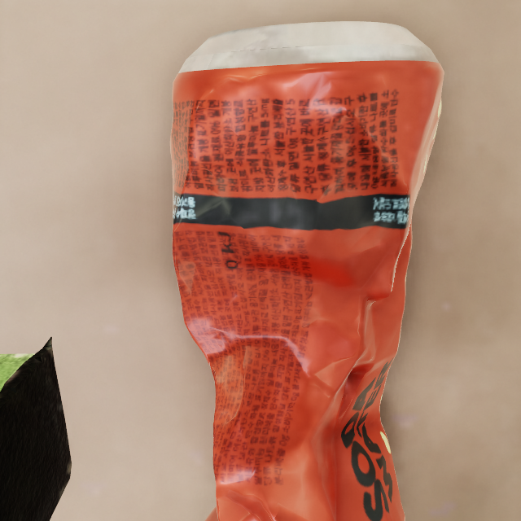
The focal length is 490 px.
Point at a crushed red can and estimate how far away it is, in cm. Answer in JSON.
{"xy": [270, 145], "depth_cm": 7.9}
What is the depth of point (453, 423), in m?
0.146
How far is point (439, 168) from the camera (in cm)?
12.8
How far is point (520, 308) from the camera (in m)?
0.138
